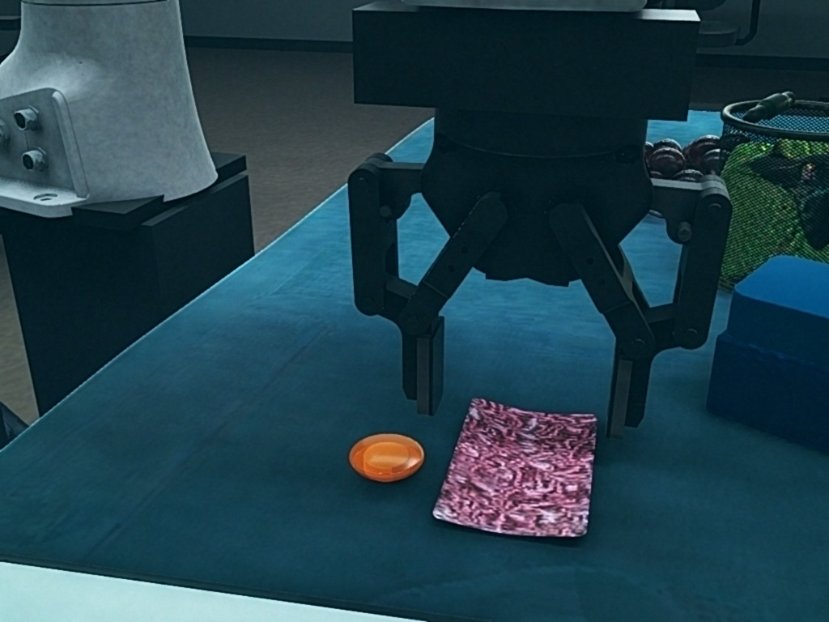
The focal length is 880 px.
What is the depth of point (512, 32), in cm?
23.0
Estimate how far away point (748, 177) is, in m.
0.49
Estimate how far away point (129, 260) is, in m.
0.65
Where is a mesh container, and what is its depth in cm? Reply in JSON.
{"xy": [758, 129], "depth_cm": 47.1}
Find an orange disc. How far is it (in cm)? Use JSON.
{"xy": [388, 450], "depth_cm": 35.3}
